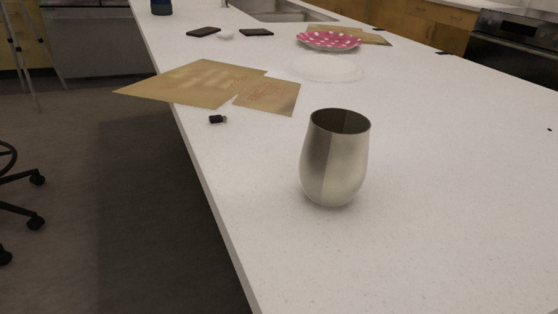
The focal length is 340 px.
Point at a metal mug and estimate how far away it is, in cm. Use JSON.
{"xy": [325, 142], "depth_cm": 39.2}
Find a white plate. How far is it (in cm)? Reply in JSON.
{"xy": [336, 65], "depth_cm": 92.8}
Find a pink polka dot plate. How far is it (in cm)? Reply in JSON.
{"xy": [330, 39], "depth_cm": 124.6}
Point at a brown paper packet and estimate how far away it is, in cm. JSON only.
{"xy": [187, 78], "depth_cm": 80.5}
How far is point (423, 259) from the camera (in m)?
0.380
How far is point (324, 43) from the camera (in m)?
1.194
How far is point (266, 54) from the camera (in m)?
1.040
